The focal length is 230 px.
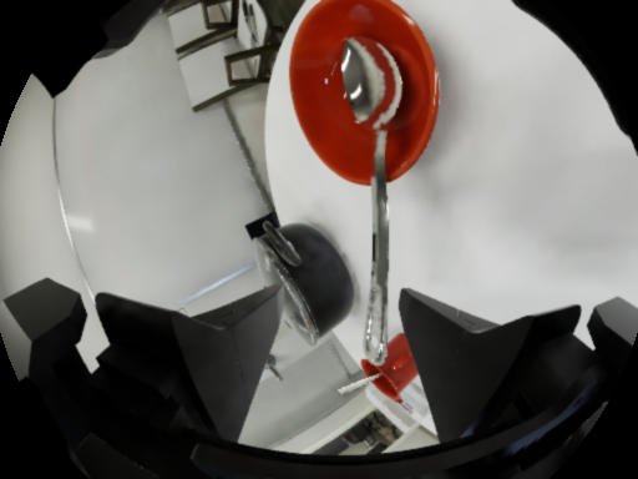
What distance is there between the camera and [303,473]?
0.018 metres

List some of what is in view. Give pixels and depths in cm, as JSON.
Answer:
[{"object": "armchair", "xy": [207, 71], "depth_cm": 100.8}, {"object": "black pot", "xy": [334, 293], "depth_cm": 37.3}, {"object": "cookware", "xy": [262, 255], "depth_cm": 38.7}, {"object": "spoon", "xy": [369, 66], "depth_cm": 16.4}]

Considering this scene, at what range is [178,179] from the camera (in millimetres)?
1070

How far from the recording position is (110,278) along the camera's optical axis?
2.884 feet

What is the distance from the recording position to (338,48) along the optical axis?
0.550 feet

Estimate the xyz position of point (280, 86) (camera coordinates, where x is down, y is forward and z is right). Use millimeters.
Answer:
(-247, 311, -62)

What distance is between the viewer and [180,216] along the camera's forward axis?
1.075 metres

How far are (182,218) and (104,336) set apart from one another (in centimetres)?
89.3

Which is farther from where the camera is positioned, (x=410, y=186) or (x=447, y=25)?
(x=410, y=186)

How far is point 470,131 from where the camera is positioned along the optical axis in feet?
0.435

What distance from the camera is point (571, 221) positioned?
3.43 inches

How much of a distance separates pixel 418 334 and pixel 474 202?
137 mm

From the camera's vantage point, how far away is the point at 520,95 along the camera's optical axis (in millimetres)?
85

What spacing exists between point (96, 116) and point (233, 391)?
5.806ft

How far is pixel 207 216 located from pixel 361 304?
1.022 meters

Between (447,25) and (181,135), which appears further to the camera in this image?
(181,135)

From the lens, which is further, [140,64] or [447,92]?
[140,64]

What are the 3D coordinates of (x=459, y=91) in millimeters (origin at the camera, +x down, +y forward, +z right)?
(-109, 122, 104)
